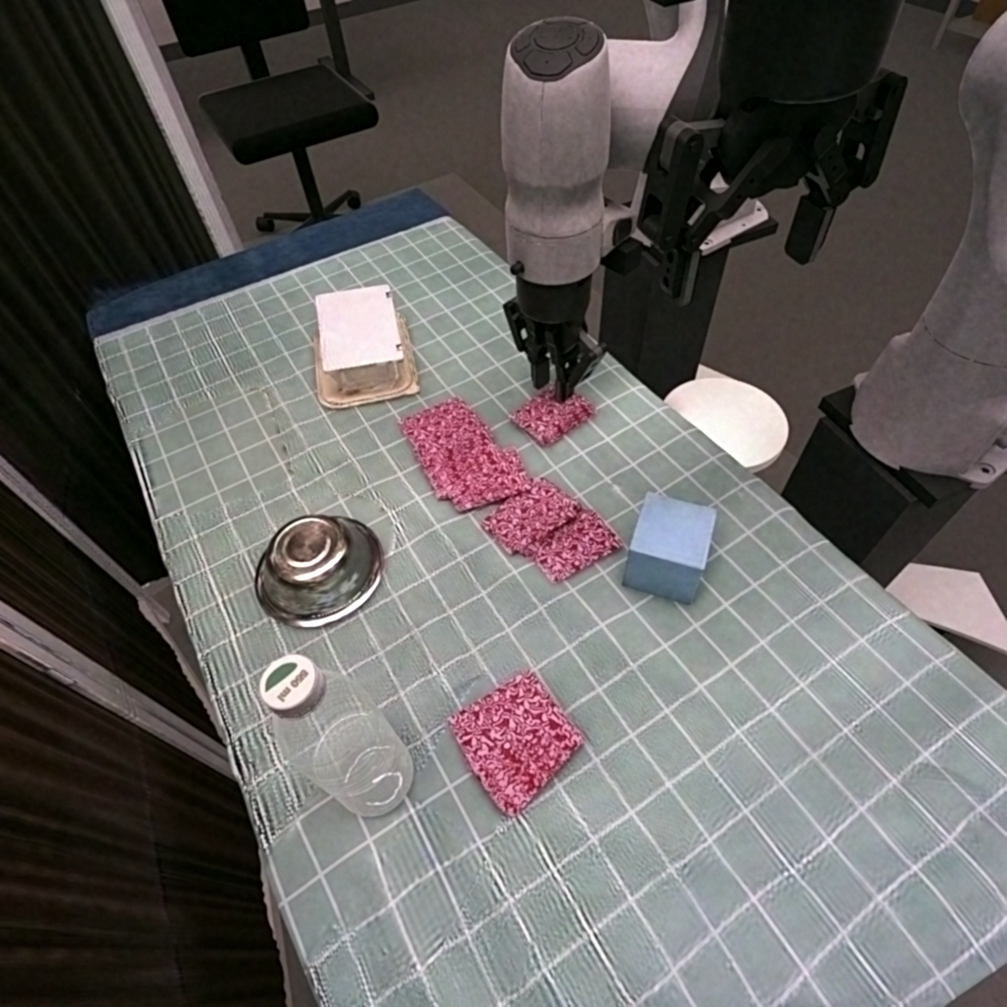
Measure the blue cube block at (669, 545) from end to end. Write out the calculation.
True size ≈ 9.6 cm
Edges: (657, 596), (681, 501)
Size in the image = √((681 - 657)² + (596 - 501)²) = 98 px
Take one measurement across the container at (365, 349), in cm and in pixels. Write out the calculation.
True size ≈ 9.8 cm
Edges: (321, 344), (398, 332)
Size in the image = √((398 - 321)² + (344 - 332)²) = 78 px
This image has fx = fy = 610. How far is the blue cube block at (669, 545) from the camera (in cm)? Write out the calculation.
Depth = focal length × true size / size in the image = 610 × 9.6 / 98 = 59.8 cm
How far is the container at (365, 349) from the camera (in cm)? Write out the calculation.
Depth = focal length × true size / size in the image = 610 × 9.8 / 78 = 76.6 cm
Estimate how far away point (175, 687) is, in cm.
106.8
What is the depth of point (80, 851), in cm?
59.7
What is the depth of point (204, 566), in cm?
65.4
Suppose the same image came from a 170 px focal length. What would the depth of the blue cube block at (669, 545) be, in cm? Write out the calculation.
Depth = focal length × true size / size in the image = 170 × 9.6 / 98 = 16.7 cm
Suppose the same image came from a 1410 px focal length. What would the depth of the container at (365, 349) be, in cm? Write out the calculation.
Depth = focal length × true size / size in the image = 1410 × 9.8 / 78 = 177.2 cm
